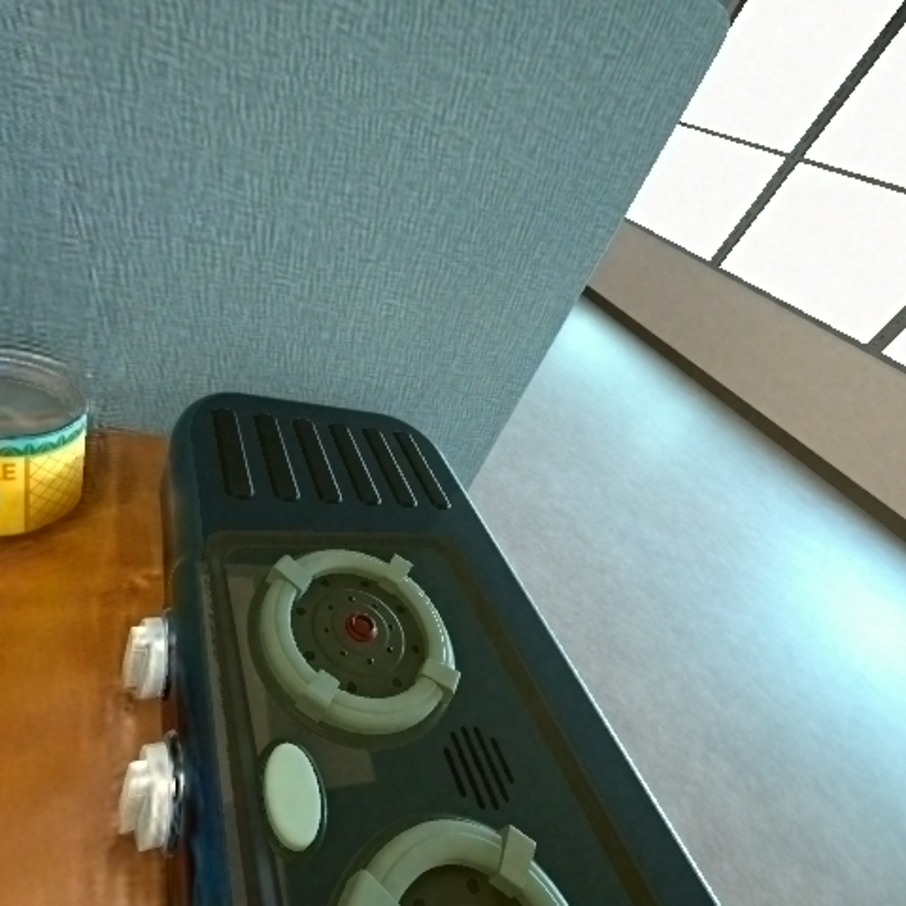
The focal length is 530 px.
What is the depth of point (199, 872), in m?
0.143
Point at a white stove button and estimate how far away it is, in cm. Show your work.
Pixel: (287, 769)
Edge pixels: (264, 801), (318, 793)
Span in the image = √((318 - 264)² + (801 - 793)²) = 55 px
Physical span ≈ 1.7 cm
Distance = focal length · physical span / span in the image = 530 · 1.7 / 55 = 16.4 cm
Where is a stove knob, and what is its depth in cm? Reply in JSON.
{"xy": [138, 808], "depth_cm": 16.3}
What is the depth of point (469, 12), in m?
0.239
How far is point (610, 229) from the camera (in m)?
0.336
